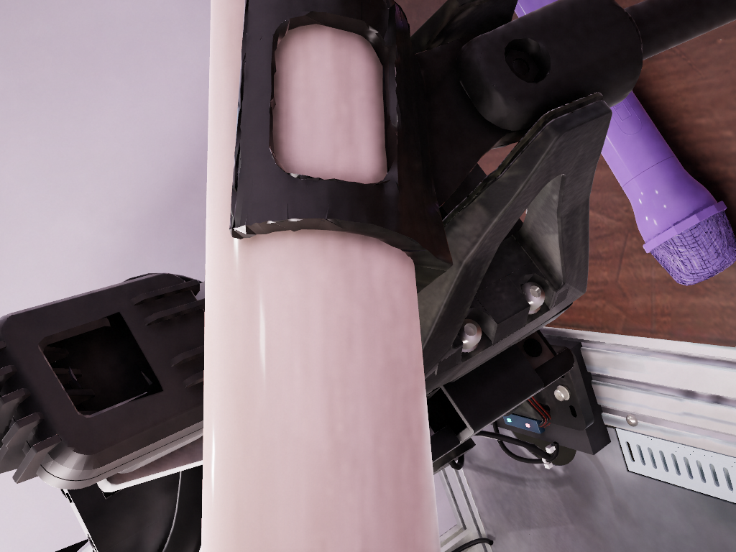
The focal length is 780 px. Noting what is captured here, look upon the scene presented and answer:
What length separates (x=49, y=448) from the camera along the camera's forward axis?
142mm

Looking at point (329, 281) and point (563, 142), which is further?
point (563, 142)

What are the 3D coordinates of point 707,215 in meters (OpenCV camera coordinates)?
(0.189, -0.034, 0.432)

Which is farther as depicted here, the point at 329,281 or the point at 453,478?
the point at 453,478

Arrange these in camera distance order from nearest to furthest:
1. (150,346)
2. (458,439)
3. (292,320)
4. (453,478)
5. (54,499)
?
(292,320) → (150,346) → (458,439) → (54,499) → (453,478)

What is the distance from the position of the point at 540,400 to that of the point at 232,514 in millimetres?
580

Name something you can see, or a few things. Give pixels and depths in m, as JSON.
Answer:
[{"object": "purple microphone", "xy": [673, 218], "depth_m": 0.438}]

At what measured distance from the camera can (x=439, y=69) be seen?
144 millimetres

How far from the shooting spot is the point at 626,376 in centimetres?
59.1

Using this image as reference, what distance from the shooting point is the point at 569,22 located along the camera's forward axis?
0.148 m

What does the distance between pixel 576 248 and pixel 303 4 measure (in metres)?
0.096

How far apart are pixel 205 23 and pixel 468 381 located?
0.680m

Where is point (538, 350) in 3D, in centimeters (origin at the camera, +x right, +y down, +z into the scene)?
(4.8, 2.1, 21.9)

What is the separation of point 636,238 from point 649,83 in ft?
0.355

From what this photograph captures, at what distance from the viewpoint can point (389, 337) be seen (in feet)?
0.360

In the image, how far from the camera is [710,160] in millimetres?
454

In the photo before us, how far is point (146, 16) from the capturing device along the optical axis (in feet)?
2.489

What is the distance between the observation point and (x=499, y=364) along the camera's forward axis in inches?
8.02
